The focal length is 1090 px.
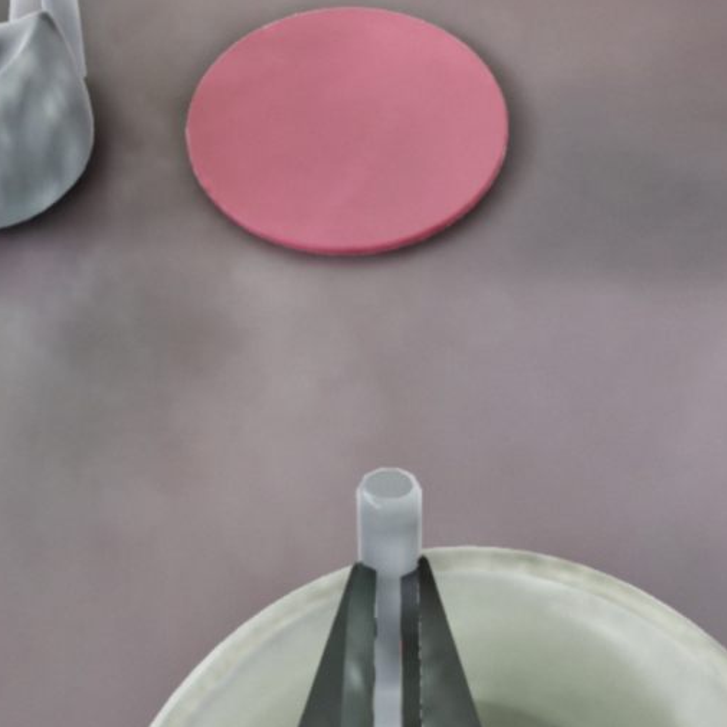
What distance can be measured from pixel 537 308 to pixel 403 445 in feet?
0.17

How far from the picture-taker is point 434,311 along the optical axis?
0.914 ft

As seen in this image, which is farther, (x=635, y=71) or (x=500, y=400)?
(x=635, y=71)

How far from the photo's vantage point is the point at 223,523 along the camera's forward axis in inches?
9.87

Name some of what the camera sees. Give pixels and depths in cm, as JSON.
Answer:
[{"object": "red round coaster", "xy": [275, 147], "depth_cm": 30.3}]

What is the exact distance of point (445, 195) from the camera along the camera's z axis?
0.961 ft

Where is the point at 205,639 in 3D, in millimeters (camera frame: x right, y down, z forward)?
(-34, 60, 237)

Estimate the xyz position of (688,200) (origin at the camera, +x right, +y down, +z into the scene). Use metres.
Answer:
(0.089, -0.044, 0.295)

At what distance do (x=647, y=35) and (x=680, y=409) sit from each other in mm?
129

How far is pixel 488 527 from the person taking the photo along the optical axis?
0.25 meters

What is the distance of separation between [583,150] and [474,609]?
6.97 inches

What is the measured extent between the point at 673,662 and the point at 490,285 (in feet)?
0.48

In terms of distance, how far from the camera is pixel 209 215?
296 millimetres

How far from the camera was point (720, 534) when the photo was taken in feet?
0.81

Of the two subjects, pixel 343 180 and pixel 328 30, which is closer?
pixel 343 180

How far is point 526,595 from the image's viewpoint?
0.15 metres

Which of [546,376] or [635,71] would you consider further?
[635,71]

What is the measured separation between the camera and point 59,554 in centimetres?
24.8
